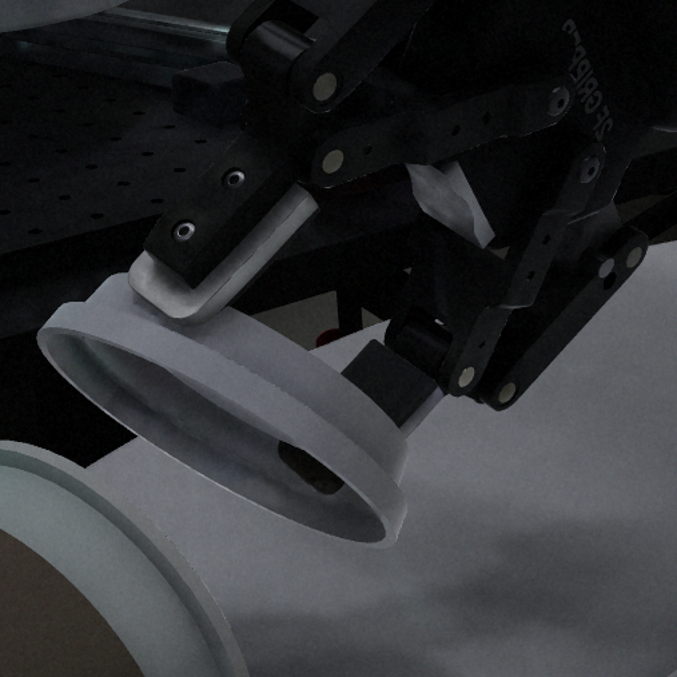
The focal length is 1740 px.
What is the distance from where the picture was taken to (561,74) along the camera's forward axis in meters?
0.370

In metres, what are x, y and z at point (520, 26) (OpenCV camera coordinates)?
(0.038, -0.065, 0.364)

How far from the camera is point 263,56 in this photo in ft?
1.099

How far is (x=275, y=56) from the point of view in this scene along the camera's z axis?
333mm

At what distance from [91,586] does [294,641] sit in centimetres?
11.4

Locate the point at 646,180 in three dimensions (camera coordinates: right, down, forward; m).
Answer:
(0.130, -0.066, 0.734)

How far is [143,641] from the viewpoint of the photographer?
0.311 m

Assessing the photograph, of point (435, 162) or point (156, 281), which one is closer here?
point (156, 281)

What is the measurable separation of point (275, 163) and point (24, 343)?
0.256m

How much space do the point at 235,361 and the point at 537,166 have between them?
0.094 m

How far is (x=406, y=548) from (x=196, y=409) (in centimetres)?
7.3

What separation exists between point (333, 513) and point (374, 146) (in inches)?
3.83

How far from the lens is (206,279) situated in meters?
0.344

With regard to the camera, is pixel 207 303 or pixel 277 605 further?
pixel 277 605

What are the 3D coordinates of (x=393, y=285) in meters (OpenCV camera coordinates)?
(0.022, -0.021, 0.691)

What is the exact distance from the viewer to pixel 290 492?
0.415m

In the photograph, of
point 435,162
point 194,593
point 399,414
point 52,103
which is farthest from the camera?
point 52,103

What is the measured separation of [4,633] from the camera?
0.300 metres

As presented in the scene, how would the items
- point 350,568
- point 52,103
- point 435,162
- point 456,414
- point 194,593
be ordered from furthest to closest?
point 52,103 → point 456,414 → point 350,568 → point 435,162 → point 194,593

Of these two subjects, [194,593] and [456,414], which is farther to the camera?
[456,414]

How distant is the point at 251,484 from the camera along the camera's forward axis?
41.8 cm

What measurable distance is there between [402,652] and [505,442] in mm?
105

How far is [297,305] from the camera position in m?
2.376
